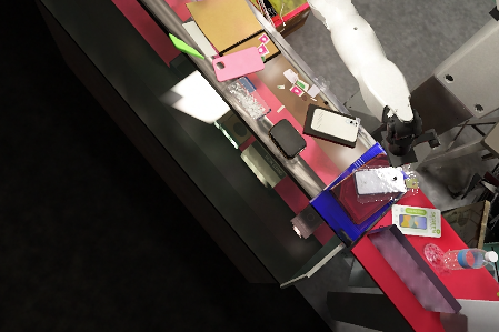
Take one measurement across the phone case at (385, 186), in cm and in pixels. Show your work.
Physical size: about 10.2 cm
Edges: (384, 165), (387, 199)
Size in pixels = sqrt((387 - 384)^2 + (199 - 165)^2) = 34 px
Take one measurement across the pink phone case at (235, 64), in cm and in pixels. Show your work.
Physical size: about 15.4 cm
Edges: (214, 71), (261, 57)
Size in pixels = sqrt((261 - 214)^2 + (71 - 57)^2) = 49 px
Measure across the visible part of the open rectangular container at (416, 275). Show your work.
Physical size: about 28.3 cm
Edges: (378, 227), (447, 313)
Size in pixels = sqrt((447 - 378)^2 + (313 - 227)^2) = 110 px
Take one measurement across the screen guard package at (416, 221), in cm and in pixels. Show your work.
Physical size: about 8.4 cm
Edges: (415, 235), (418, 207)
Size in pixels = sqrt((418 - 415)^2 + (235 - 207)^2) = 28 px
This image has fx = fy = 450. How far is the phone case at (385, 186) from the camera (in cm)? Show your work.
Distance = focal length * physical size / size in pixels = 450 * 10.2 / 34 = 135.0 cm
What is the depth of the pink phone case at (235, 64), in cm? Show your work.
Distance = focal length * physical size / size in pixels = 450 * 15.4 / 49 = 141.4 cm
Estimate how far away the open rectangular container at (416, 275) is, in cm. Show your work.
Distance = focal length * physical size / size in pixels = 450 * 28.3 / 110 = 115.8 cm
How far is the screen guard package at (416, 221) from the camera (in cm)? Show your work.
Distance = focal length * physical size / size in pixels = 450 * 8.4 / 28 = 135.0 cm
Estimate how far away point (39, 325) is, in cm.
197.4
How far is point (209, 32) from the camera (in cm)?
140.2
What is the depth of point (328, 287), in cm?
232.2
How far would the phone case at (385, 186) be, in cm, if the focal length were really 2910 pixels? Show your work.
Distance = focal length * physical size / size in pixels = 2910 * 10.2 / 34 = 873.0 cm
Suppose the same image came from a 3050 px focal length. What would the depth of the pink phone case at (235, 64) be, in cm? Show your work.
Distance = focal length * physical size / size in pixels = 3050 * 15.4 / 49 = 958.6 cm
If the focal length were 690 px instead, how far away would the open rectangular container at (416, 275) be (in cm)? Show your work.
Distance = focal length * physical size / size in pixels = 690 * 28.3 / 110 = 177.5 cm
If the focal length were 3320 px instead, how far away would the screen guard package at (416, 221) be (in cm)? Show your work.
Distance = focal length * physical size / size in pixels = 3320 * 8.4 / 28 = 996.0 cm
